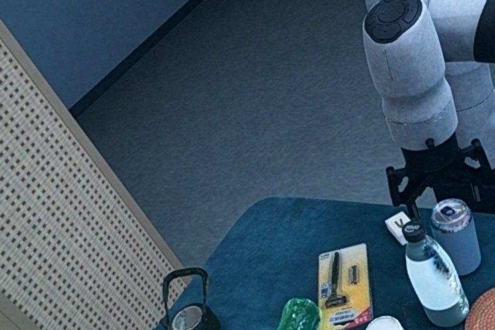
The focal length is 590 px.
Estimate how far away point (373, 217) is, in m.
1.158
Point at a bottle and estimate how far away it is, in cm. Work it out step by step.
Position in the image: (448, 294)
Endpoints: (415, 290), (456, 273)
Span in pixels = sqrt((456 - 415)**2 + (290 - 273)**2) = 44 px
True span ~ 6.5 cm
Depth = focal length * true span / span in pixels = 590 * 6.5 / 44 = 87.2 cm
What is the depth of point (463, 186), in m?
1.131
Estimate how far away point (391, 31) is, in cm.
65.5
